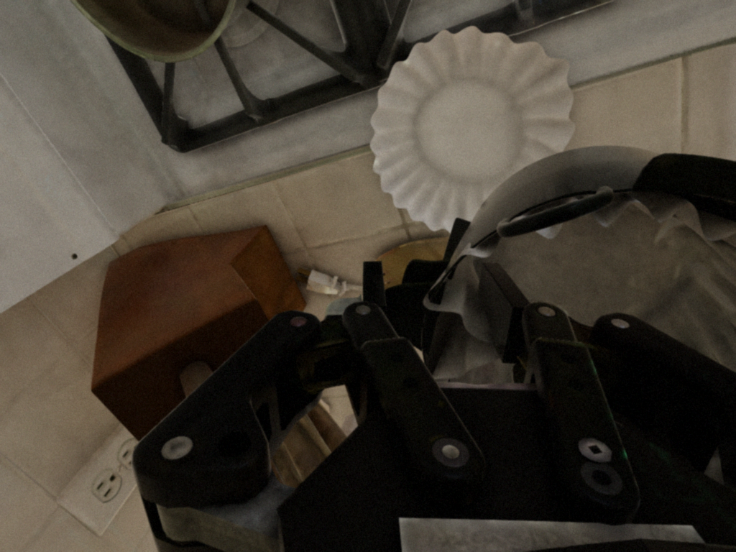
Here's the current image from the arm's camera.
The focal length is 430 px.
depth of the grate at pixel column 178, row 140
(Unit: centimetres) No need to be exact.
42 cm.
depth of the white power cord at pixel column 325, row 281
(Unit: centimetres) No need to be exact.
46 cm.
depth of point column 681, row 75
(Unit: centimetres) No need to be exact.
30 cm.
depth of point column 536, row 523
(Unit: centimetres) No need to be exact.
7 cm.
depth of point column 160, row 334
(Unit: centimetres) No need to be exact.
30 cm.
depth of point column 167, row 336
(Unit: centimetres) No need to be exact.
30 cm.
